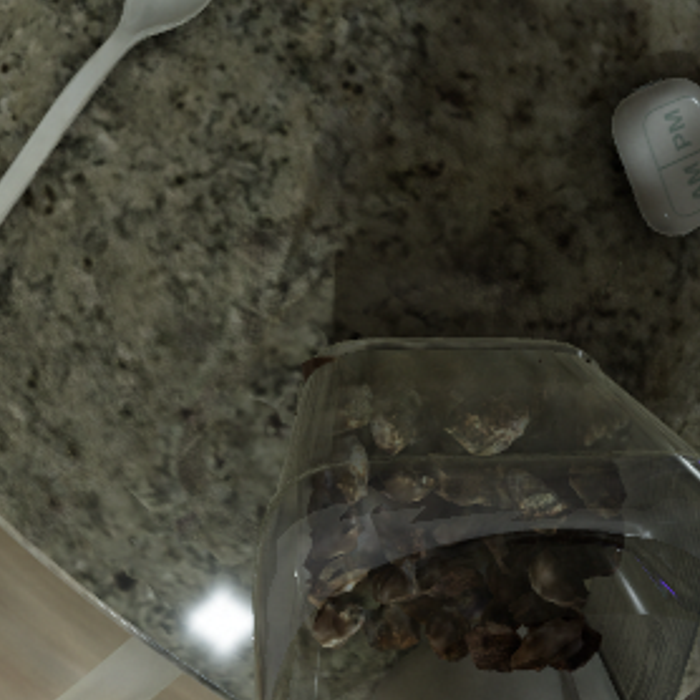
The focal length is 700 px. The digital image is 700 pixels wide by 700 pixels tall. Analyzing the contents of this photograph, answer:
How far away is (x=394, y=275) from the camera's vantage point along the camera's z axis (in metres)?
0.279

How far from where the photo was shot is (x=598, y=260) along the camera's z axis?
0.277 m

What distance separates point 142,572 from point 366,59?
10.00 inches

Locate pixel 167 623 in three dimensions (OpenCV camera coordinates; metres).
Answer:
(-0.088, 0.139, 0.326)

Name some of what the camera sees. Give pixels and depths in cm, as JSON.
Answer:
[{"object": "white case", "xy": [663, 180], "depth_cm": 24.6}]

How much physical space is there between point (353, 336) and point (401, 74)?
4.20 inches

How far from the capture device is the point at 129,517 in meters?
0.310

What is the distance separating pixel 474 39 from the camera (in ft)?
0.832

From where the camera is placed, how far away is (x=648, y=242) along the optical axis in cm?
27.4

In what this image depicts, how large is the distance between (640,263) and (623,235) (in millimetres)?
15

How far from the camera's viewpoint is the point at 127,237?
27.6 centimetres

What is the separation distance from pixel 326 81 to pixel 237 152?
45mm

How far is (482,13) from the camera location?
9.87 inches

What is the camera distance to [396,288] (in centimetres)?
28.0

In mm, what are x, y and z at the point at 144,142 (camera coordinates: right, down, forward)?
(-83, -83, 265)
